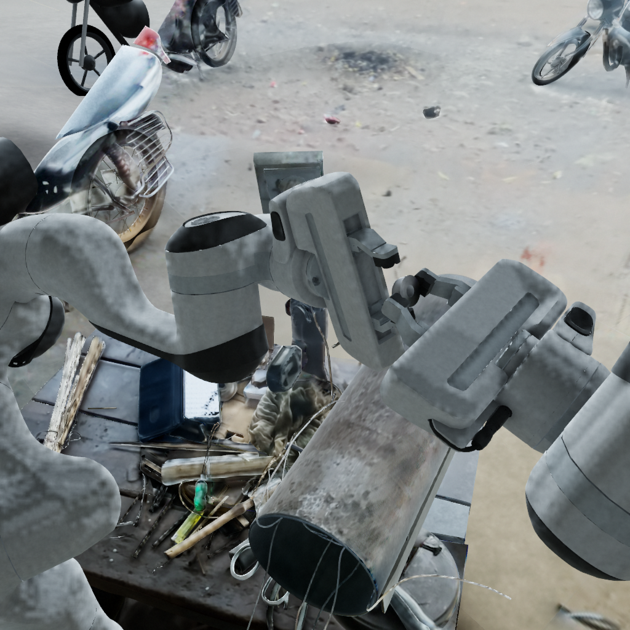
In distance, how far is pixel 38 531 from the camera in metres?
0.709

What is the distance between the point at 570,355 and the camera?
20.00 inches

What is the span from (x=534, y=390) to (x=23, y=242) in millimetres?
637

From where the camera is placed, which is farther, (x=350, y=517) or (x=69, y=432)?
(x=69, y=432)

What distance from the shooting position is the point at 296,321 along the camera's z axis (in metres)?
1.247

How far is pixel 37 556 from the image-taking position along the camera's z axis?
28.05 inches

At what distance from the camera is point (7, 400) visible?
835mm

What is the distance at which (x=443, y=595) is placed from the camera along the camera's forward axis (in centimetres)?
100.3

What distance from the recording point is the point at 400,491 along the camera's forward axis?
672 millimetres

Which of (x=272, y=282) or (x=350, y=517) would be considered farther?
(x=272, y=282)

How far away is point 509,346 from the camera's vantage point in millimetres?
522

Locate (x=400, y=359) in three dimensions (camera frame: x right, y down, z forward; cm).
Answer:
(6.7, 3.5, 50.8)

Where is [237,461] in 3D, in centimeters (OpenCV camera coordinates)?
(-14.3, 27.1, 121.2)

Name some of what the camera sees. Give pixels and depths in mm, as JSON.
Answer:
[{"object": "long wooden rod", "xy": [192, 540], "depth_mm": 1081}]

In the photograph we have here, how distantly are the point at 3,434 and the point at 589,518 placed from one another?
2.155 feet

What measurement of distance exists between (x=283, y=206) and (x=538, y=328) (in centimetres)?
26.3

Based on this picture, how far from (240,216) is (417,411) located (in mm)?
310

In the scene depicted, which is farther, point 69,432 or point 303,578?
point 69,432
